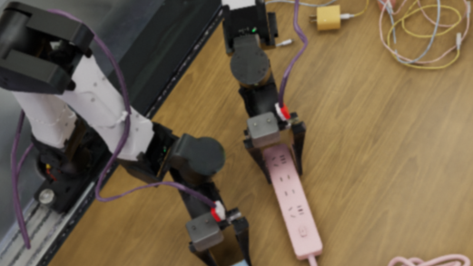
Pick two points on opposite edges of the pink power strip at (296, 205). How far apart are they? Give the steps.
True size ~ 4.5 cm
Endpoints: (281, 211), (307, 202)
Size in pixels = sqrt((307 - 281)**2 + (211 - 202)**2) = 28 px
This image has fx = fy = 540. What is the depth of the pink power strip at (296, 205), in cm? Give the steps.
Distance = focal length * true size / size in pixels = 540 * 4.5 / 28 = 86.8 cm
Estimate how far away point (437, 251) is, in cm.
83.6
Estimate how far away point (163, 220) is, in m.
0.96
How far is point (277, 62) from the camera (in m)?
1.05
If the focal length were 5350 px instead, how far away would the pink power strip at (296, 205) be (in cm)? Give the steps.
Distance = focal length * true size / size in pixels = 5350 * 4.5 / 28 = 859.8 cm
